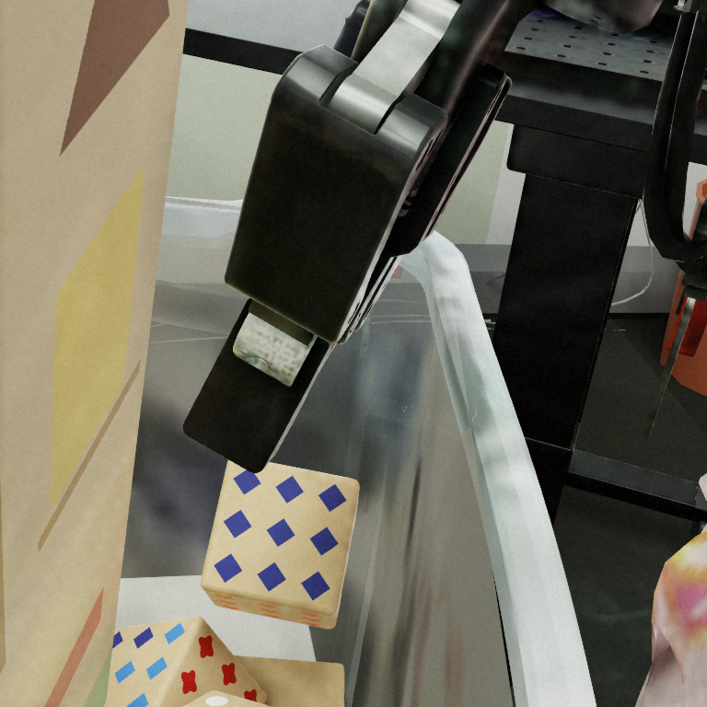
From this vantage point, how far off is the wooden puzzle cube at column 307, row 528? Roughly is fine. Approximately 44 centimetres.
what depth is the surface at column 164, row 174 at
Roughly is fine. I'd say 20 centimetres.
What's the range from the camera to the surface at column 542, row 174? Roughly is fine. About 73 centimetres from the camera.
